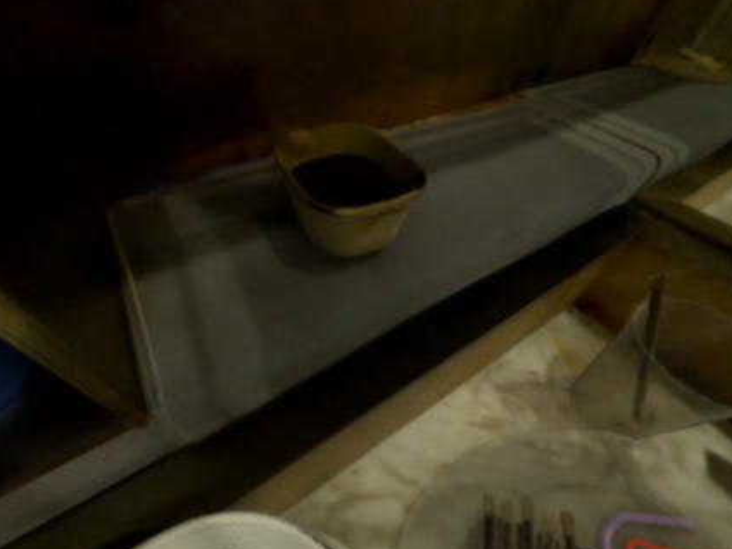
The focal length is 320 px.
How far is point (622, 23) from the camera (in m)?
0.458
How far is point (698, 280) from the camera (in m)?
0.296
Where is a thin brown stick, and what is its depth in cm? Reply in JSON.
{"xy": [662, 282], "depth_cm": 19.4}
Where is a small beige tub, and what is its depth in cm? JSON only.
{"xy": [334, 168], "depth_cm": 21.5}
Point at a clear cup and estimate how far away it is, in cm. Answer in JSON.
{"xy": [706, 375], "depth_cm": 26.7}
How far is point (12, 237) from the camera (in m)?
0.096
